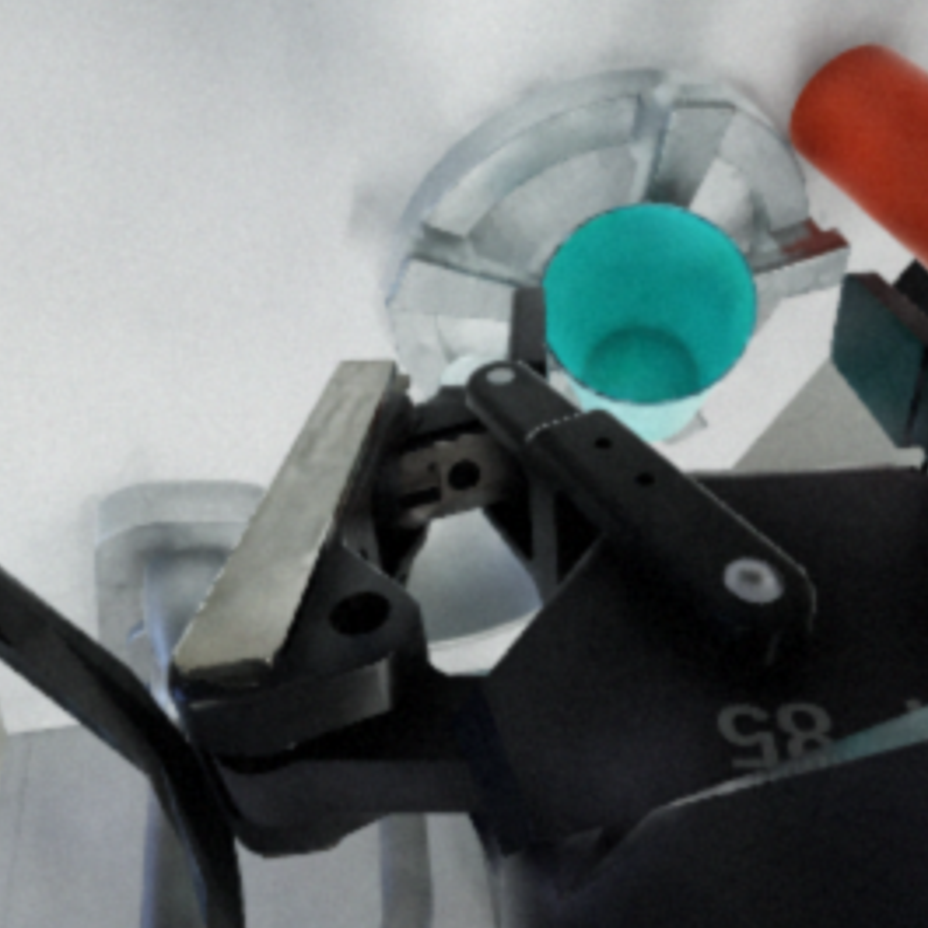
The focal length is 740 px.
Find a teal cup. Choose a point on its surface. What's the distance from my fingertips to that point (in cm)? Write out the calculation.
Where the fingertips would meet: pixel (686, 306), depth: about 16.9 cm
Teal cup: pixel (660, 344), depth: about 22.9 cm
Forward = object depth - fingertip depth = 22.9 - 16.9 = 6.0 cm
Right of the fingertips: about 0.4 cm
Down from the fingertips: about 0.6 cm
Distance = sqrt(forward^2 + right^2 + down^2) = sqrt(6.0^2 + 0.4^2 + 0.6^2) = 6.0 cm
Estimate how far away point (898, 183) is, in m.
0.173
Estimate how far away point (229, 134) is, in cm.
16.7
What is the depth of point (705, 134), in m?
0.170
